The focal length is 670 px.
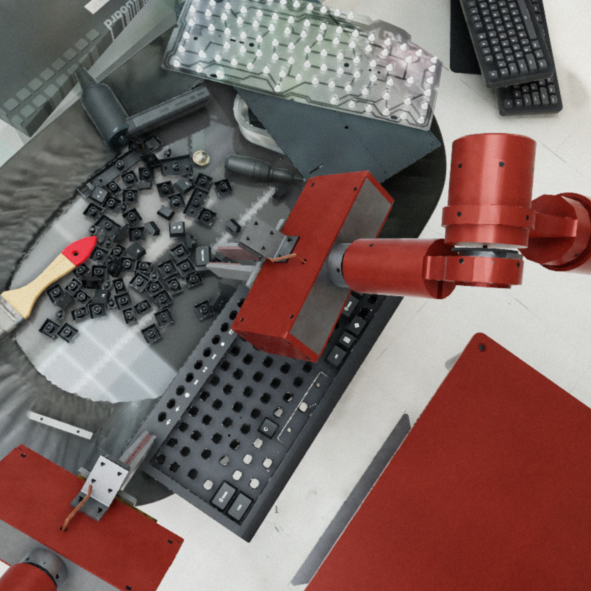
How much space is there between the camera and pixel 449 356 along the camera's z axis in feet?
3.97

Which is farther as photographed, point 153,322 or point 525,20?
point 525,20

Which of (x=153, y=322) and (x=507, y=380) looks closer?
(x=153, y=322)

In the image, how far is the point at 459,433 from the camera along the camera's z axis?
909 millimetres

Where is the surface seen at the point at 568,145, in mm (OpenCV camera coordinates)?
(547, -300, 1364)

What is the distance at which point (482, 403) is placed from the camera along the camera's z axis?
92.4cm

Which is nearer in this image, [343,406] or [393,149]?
[393,149]

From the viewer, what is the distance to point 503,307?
1249 millimetres

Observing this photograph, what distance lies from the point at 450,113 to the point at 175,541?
1074 millimetres

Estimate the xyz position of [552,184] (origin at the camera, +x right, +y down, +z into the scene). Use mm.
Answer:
(505, -219, 1335)

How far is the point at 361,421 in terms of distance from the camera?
1159 mm

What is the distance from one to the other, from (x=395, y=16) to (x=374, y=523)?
1040mm

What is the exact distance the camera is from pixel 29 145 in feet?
2.51

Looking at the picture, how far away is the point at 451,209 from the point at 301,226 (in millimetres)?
173

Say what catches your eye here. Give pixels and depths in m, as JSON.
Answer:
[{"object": "black wide keycap", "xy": [184, 167], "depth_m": 0.779}, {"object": "black full keyboard", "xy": [492, 18], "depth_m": 1.327}]

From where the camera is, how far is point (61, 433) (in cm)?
67.7

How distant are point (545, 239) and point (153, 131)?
48.4 centimetres

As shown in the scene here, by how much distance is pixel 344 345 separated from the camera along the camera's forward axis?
720 mm
